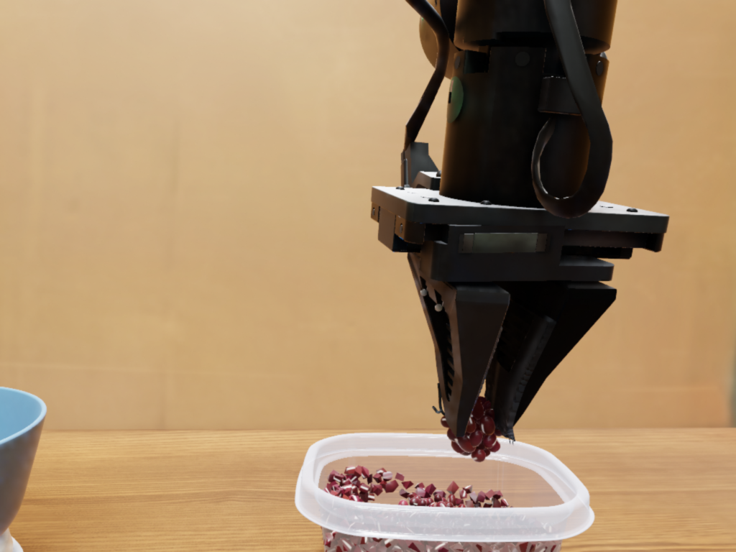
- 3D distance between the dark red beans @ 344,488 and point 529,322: 17.8 centimeters
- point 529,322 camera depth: 23.4 centimeters
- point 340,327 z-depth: 63.2 centimeters
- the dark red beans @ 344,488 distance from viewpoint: 34.9 centimeters
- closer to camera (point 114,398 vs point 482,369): Point 482,369
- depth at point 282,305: 62.1 centimeters
